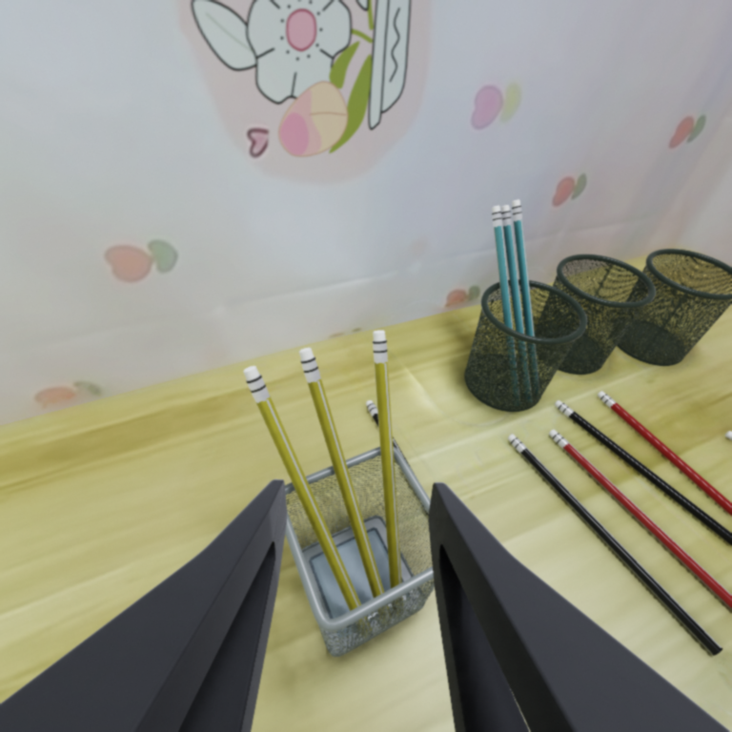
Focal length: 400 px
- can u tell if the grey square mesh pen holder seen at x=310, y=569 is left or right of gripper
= left
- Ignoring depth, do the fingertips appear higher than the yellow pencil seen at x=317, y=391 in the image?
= no
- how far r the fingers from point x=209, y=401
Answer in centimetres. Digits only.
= 30.9
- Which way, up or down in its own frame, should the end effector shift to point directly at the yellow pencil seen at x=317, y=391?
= down
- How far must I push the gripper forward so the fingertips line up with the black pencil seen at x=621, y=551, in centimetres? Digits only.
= 11.4
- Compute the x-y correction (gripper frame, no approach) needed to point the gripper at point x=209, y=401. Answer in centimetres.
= 14.6 left / 12.5 down
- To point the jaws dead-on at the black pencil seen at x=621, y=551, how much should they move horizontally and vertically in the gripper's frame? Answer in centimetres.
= 18.7 right / 17.2 down
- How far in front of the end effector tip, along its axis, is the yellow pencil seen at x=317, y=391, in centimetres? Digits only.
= 10.1
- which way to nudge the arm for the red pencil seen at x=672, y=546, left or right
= right
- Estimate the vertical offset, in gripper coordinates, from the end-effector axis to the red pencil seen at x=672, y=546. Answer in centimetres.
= 17.3 down
